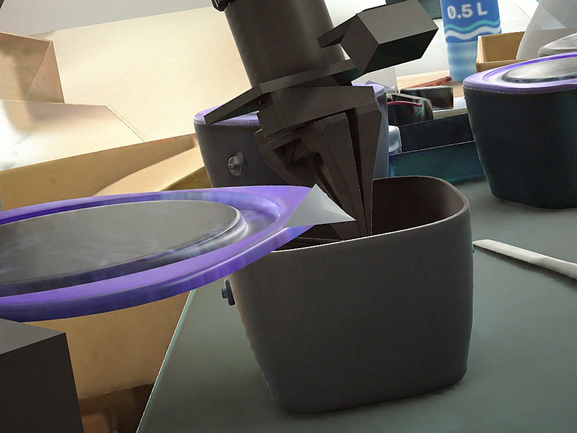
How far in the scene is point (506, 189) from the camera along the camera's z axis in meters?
1.219

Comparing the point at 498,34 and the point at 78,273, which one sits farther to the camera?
the point at 498,34

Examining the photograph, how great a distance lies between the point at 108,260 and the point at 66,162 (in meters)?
1.635

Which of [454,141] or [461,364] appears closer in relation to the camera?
[461,364]

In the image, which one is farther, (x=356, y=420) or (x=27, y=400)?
(x=356, y=420)

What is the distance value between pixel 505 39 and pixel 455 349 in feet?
2.935

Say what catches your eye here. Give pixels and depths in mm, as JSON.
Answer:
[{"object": "dark gray container", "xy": [381, 319], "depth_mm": 801}]

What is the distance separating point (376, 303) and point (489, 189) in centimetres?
50.8

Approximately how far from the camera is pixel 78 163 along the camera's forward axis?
6.596 feet

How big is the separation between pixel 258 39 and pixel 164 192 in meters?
0.349

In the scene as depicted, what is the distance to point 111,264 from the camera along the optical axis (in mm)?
392

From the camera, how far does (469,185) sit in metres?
1.313

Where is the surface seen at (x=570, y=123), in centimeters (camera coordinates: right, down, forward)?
(21.9, -7.2, 114.4)

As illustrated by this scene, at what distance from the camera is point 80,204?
500mm

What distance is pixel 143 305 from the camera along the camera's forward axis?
1.642m

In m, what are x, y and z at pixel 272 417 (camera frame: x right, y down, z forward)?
(-0.009, 0.114, 0.833)

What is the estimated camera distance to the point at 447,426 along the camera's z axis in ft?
2.559

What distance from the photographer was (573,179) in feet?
3.808
